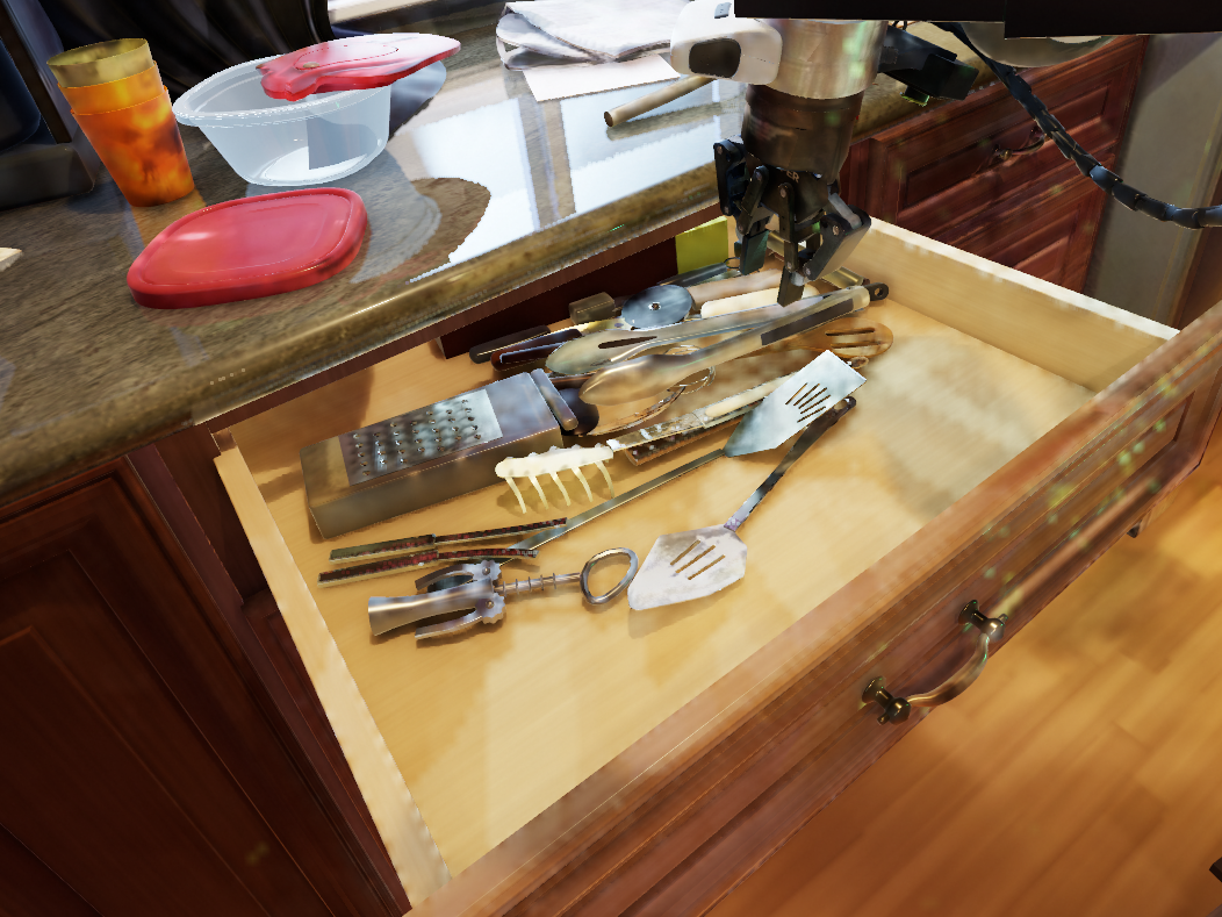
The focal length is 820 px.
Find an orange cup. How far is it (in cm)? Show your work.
Position in the image: (157, 148)
Edge pixels: (121, 109), (148, 206)
Apparent size = √((148 - 121)² + (206 - 109)²) = 101 px
Actual size ≈ 8.9 cm
Distance from the camera = focal length · actual size / apparent size = 820 · 8.9 / 101 = 72.3 cm
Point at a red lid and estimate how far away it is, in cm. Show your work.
Position in the image: (253, 262)
Edge pixels: (130, 268), (365, 228)
Apparent size = √((365 - 130)² + (268 - 228)²) = 238 px
Actual size ≈ 16.7 cm
Distance from the camera = focal length · actual size / apparent size = 820 · 16.7 / 238 = 57.5 cm
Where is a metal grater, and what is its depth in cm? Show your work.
Position in the image: (345, 492)
Edge pixels: (306, 497), (569, 408)
Apparent size = √((569 - 306)² + (497 - 408)²) = 278 px
Actual size ≈ 19.7 cm
Distance from the camera = focal length · actual size / apparent size = 820 · 19.7 / 278 = 58.1 cm
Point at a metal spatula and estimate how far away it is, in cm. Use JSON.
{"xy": [763, 434], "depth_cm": 61.7}
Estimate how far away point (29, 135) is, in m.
0.763
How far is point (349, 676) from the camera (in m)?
0.416
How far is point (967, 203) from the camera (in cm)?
95.7
